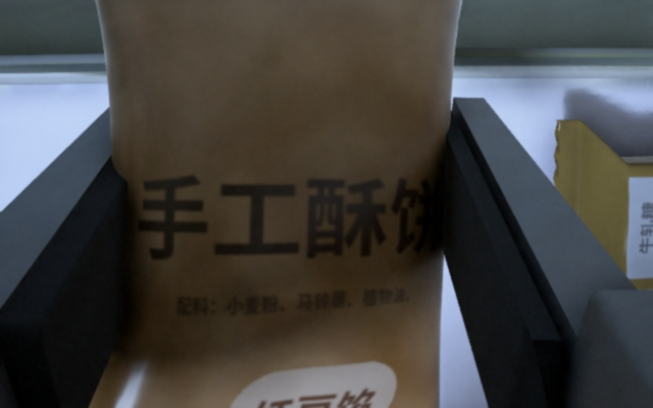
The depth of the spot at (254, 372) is 0.061 meters.
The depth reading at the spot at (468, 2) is 0.177 meters.
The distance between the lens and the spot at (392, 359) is 0.068 meters.
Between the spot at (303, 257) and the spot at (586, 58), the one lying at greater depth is the spot at (586, 58).
